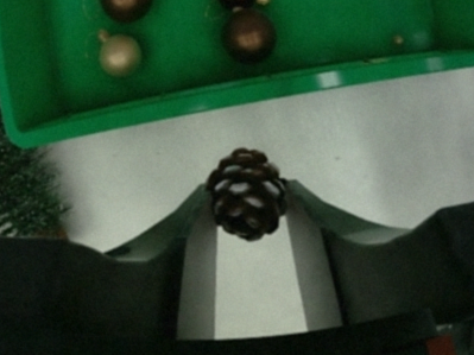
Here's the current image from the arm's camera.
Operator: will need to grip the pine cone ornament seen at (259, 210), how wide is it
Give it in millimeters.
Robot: 34 mm
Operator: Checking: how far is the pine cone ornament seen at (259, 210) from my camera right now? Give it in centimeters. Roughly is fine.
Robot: 13 cm
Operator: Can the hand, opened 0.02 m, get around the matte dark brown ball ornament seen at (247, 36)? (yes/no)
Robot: no
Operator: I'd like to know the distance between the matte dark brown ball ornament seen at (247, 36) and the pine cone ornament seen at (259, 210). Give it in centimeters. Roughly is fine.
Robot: 12 cm
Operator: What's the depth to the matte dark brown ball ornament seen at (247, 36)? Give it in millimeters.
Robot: 208 mm
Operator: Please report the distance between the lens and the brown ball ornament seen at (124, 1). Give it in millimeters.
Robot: 202 mm
